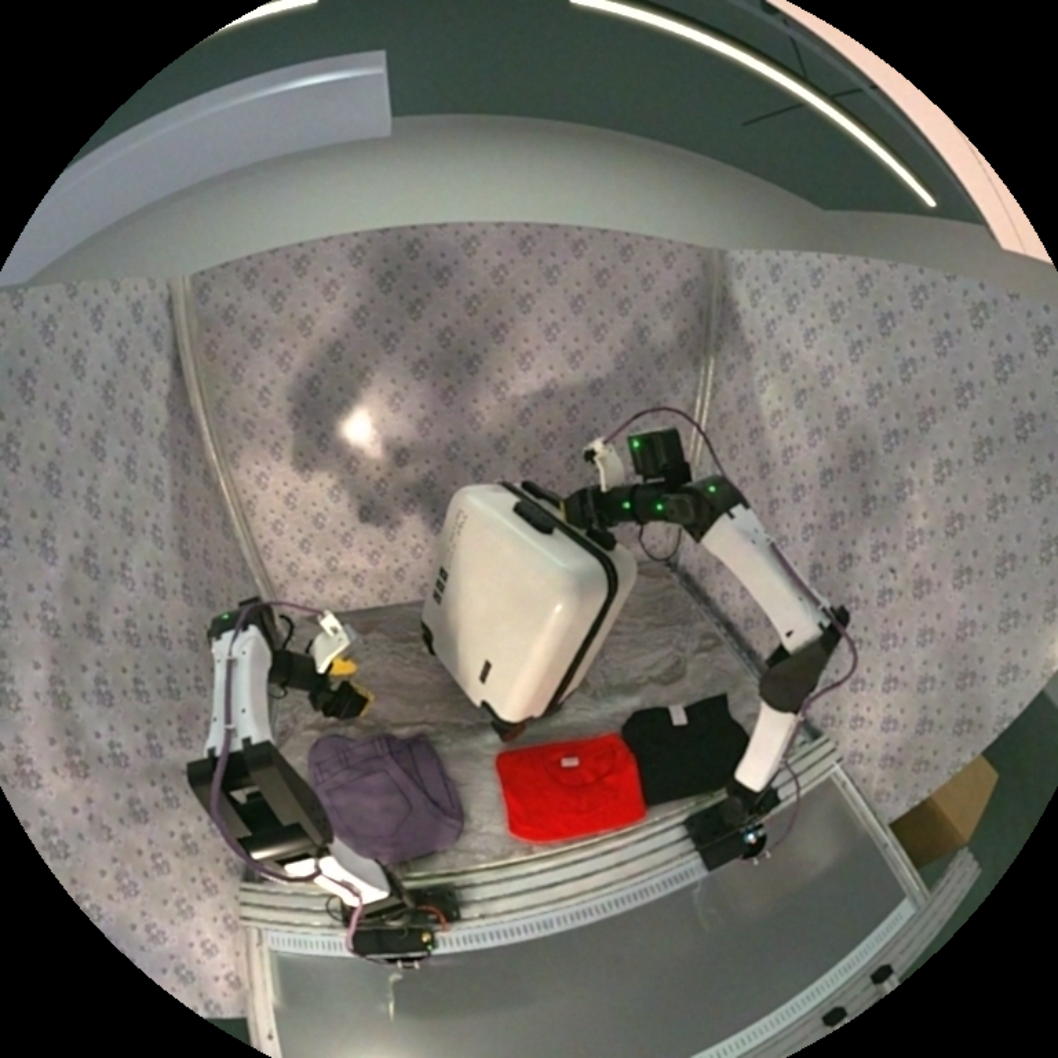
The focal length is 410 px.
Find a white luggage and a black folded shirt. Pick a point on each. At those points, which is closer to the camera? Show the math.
White luggage: at (540, 612), depth ≈ 54.3 cm
Black folded shirt: at (672, 748), depth ≈ 68.3 cm
Comparison: 54.3 < 68.3
Closer: white luggage
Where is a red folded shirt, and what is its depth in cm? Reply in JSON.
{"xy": [572, 794], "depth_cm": 62.0}
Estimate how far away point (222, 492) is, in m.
0.733
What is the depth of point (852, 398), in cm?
55.5
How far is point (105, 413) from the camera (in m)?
0.351
